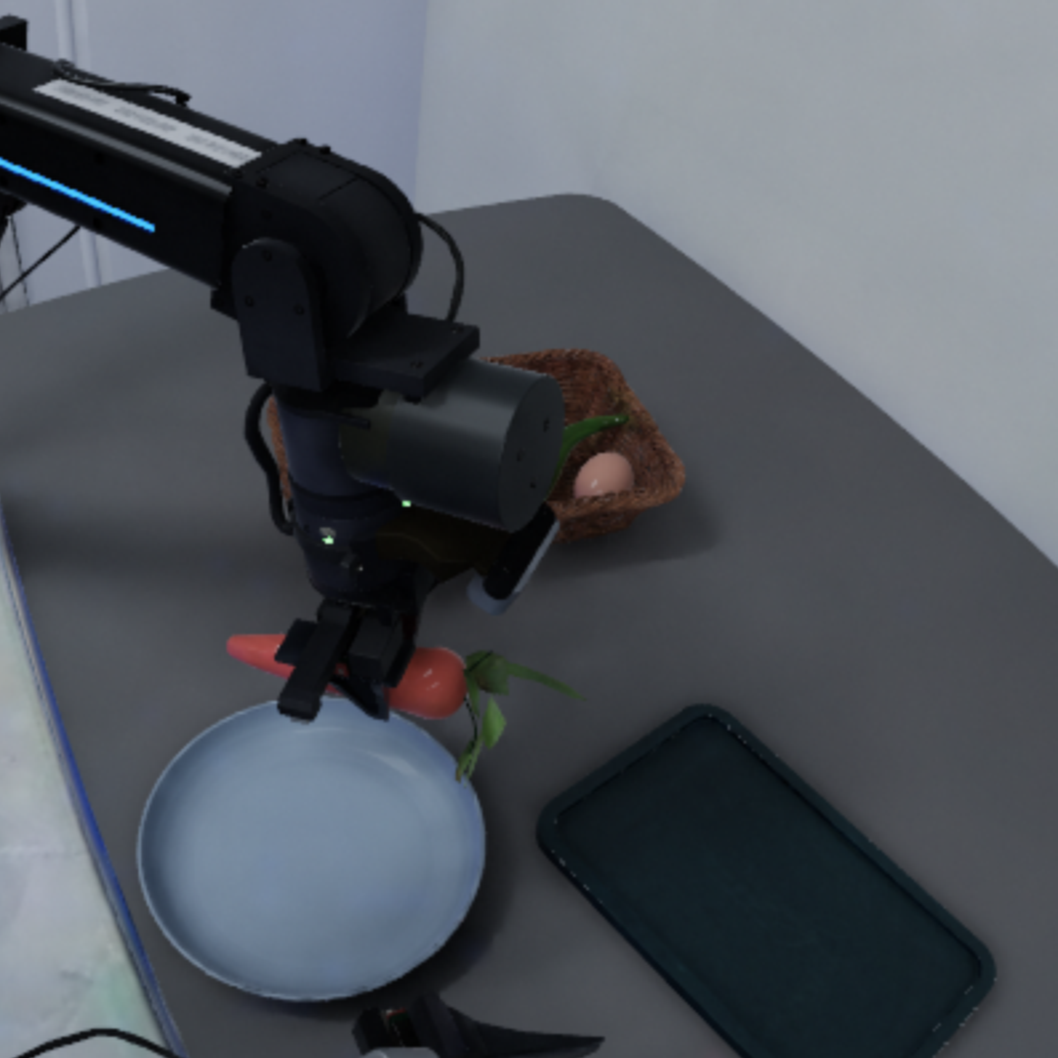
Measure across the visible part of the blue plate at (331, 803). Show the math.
Physical size ≈ 20.0 cm
Edges: (138, 867), (485, 832)
Apparent size = √((485 − 138)² + (867 − 832)²) = 349 px
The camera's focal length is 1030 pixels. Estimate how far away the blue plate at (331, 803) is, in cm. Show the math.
Depth = focal length × physical size / apparent size = 1030 × 20.0 / 349 = 59.0 cm
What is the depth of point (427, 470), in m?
0.375
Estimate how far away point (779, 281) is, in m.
1.018
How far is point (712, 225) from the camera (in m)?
1.076
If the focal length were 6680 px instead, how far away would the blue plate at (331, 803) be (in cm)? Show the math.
Depth = focal length × physical size / apparent size = 6680 × 20.0 / 349 = 382.8 cm
